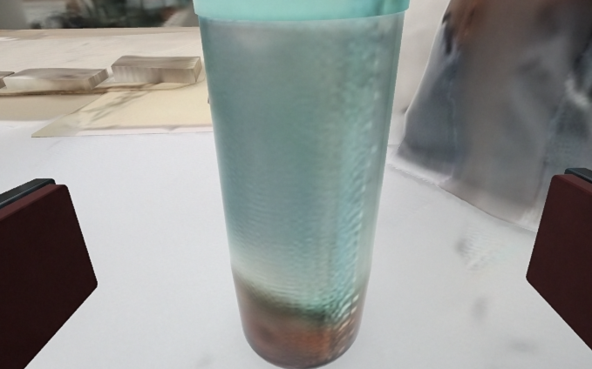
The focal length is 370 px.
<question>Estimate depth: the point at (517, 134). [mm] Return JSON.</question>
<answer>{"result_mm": 260}</answer>
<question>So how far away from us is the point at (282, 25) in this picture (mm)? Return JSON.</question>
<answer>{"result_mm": 106}</answer>
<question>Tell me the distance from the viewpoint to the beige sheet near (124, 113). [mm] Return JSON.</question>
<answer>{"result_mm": 549}</answer>
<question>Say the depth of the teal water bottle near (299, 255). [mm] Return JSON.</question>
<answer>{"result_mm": 142}</answer>
